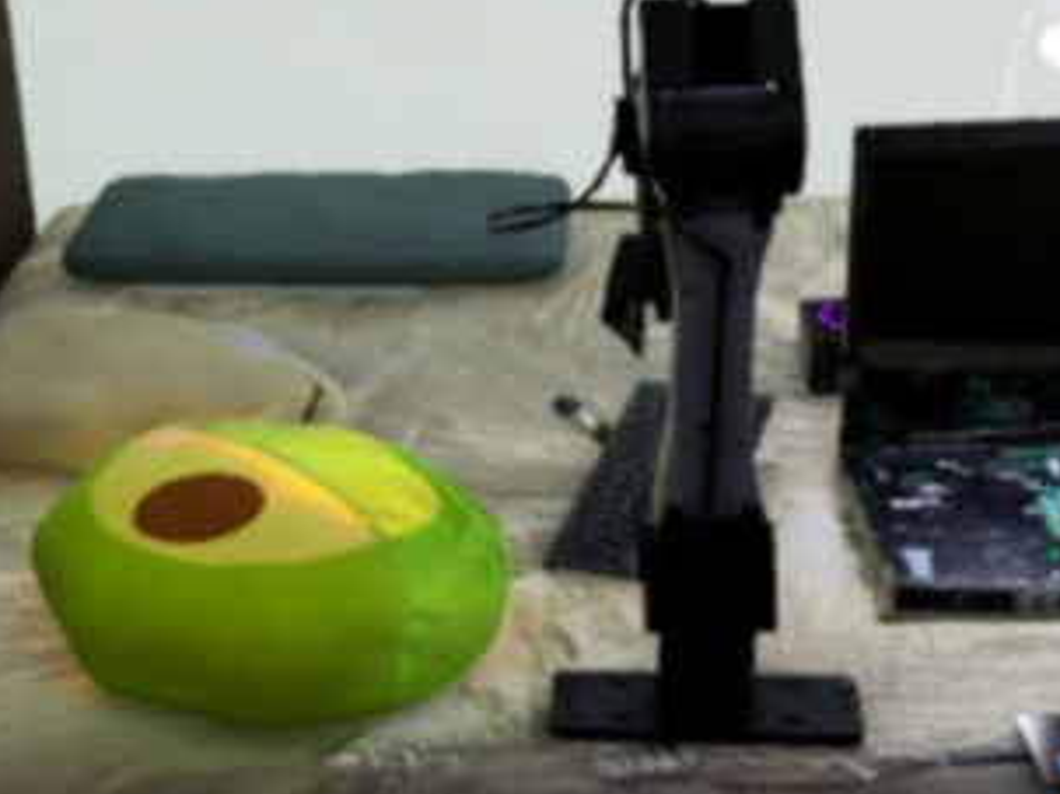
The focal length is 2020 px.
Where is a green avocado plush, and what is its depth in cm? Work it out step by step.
Position in the image: (299, 564)
Opposite edges: (35, 575), (510, 575)
Size in the image = 510 − 35 = 475 px
True size ≈ 33.3 cm
Depth = focal length × true size / size in the image = 2020 × 33.3 / 475 = 141.6 cm
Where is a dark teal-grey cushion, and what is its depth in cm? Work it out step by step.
Position in the image: (131, 218)
Opposite edges: (77, 227), (569, 227)
Size in the image = 569 − 77 = 492 px
True size ≈ 50.8 cm
Depth = focal length × true size / size in the image = 2020 × 50.8 / 492 = 208.6 cm
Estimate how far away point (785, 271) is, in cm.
200.5
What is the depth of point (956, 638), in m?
1.394
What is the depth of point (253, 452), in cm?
147.3
